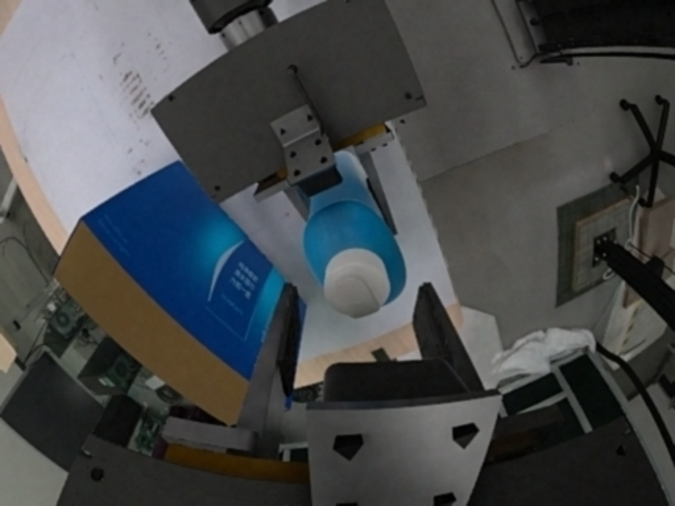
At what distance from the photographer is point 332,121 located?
16.6cm

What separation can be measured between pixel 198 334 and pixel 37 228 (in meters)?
1.782

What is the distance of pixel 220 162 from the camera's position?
0.578 ft

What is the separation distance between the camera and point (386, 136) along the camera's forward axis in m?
0.176

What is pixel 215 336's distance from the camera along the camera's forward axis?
0.224 m

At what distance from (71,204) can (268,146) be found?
0.390 meters

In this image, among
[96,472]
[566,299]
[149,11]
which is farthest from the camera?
[566,299]

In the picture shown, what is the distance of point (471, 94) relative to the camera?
547 mm

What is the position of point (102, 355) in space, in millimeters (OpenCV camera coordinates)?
(-1312, 570, 1228)

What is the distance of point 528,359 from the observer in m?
1.357

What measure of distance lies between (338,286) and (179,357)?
0.583ft

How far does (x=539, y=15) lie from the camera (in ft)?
1.265

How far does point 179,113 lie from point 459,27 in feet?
2.051

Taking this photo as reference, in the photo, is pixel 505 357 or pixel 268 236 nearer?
pixel 268 236

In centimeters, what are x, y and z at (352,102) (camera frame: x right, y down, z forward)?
(0.9, -8.9, 15.9)

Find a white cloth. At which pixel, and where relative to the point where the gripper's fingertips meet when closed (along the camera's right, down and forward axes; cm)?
(539, 348), offset (111.9, 50.8, 119.7)

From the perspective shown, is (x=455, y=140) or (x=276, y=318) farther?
(x=455, y=140)

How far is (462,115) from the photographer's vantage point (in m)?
0.572
